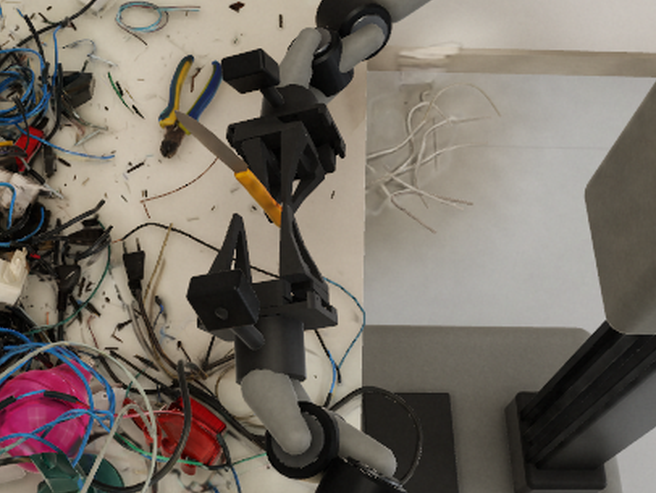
<question>Say which is nearer to the lens: the spot at pixel <614, 367> or the knife near <257, 194>.
[a] the spot at pixel <614, 367> [b] the knife near <257, 194></question>
<answer>[b] the knife near <257, 194></answer>
<question>Say which is nearer to the lens: the spot at pixel <563, 382> or the power cord near <133, 265>.
[a] the power cord near <133, 265> [b] the spot at pixel <563, 382></question>
<answer>[a] the power cord near <133, 265></answer>
<question>Say which is nearer to the lens: the spot at pixel <168, 154> or the spot at pixel <55, 404>.
[a] the spot at pixel <168, 154> [b] the spot at pixel <55, 404></question>
<answer>[b] the spot at pixel <55, 404></answer>
